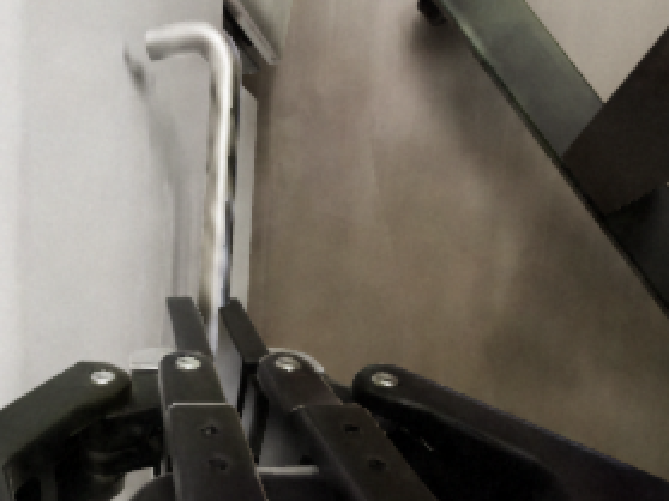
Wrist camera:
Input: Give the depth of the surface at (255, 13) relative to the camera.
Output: 23.6 inches
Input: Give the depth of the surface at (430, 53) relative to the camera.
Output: 35.7 inches
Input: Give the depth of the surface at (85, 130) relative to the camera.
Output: 6.0 inches
